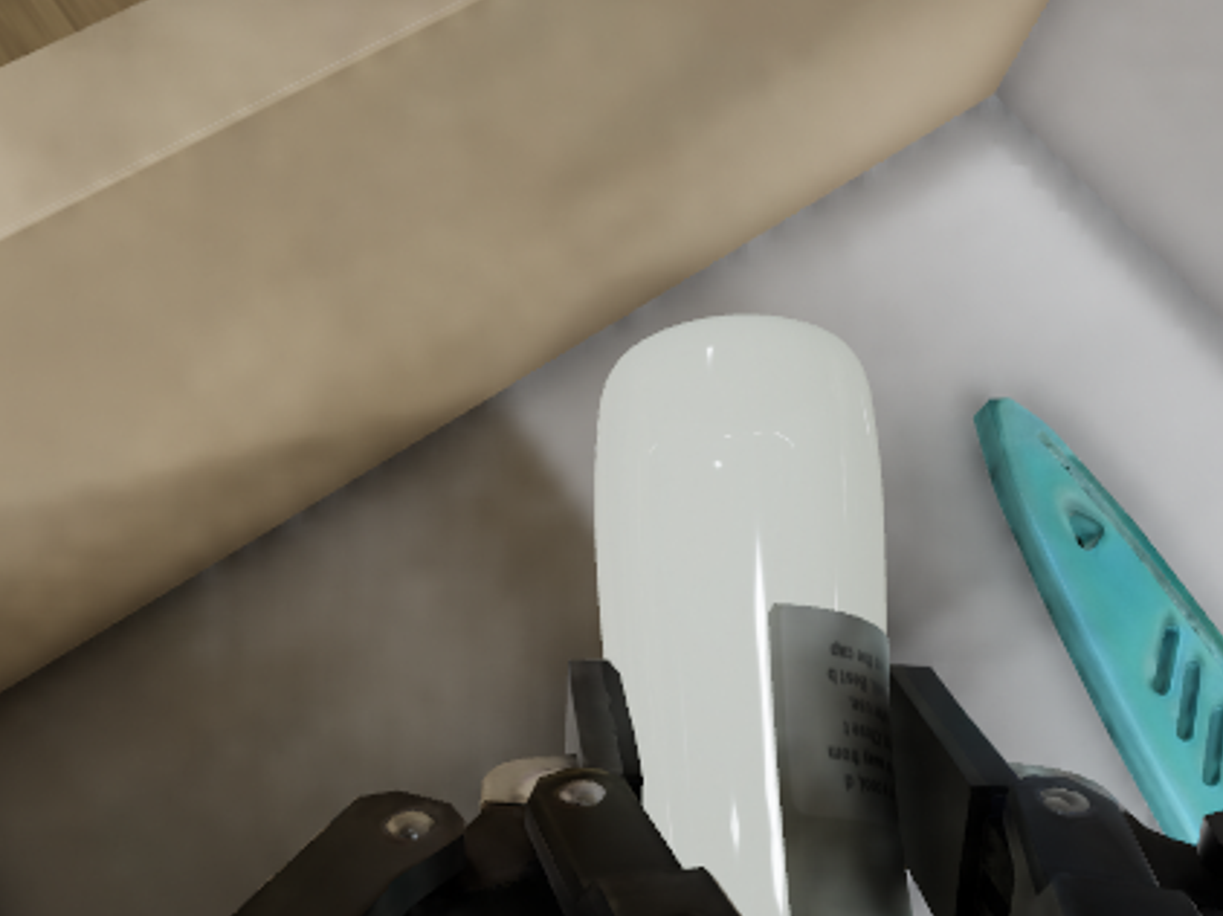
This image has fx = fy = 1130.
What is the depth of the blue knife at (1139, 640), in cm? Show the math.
Actual size ≈ 2.4 cm
Endpoints: (1081, 681), (1196, 602)
Size in pixels = √((1196 − 1081)² + (681 − 602)²) = 140 px
Depth = focal length × actual size ÷ size in pixels = 1130 × 2.4 ÷ 140 = 19.4 cm
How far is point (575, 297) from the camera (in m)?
0.198
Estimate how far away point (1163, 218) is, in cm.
22.3
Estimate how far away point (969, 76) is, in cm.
22.5
